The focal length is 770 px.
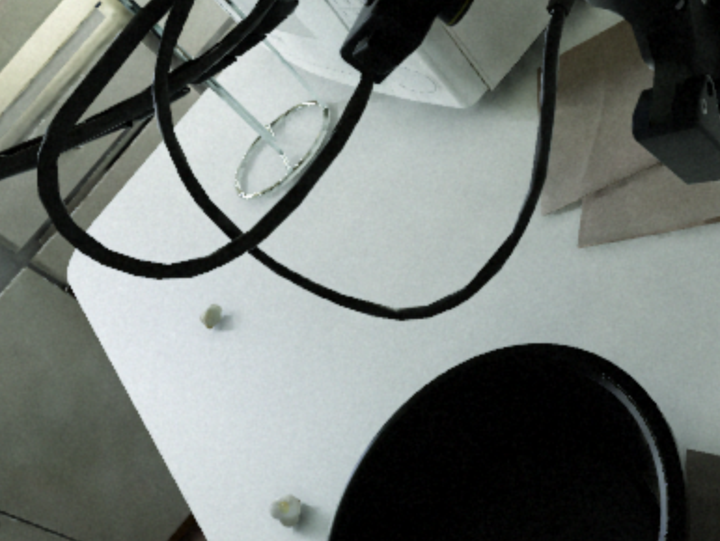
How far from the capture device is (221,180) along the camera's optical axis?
0.89 meters

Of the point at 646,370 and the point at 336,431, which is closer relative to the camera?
the point at 646,370

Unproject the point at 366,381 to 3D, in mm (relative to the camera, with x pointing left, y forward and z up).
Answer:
(-5, 516, -75)

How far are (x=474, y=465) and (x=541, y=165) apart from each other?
0.676 ft

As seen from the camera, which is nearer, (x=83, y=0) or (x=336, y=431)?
(x=336, y=431)

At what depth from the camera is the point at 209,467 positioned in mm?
578

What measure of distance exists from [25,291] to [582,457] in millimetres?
1309

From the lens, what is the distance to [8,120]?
137.0cm

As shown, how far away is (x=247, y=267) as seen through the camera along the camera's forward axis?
2.382 feet

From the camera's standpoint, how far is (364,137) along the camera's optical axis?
72.5cm

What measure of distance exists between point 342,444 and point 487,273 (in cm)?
25.4

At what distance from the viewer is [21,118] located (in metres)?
1.40

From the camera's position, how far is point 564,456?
37.1 centimetres

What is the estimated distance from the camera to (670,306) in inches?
15.23

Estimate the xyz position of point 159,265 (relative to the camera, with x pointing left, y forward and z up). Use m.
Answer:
(0.067, 0.272, 0.001)

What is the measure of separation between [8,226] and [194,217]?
692mm
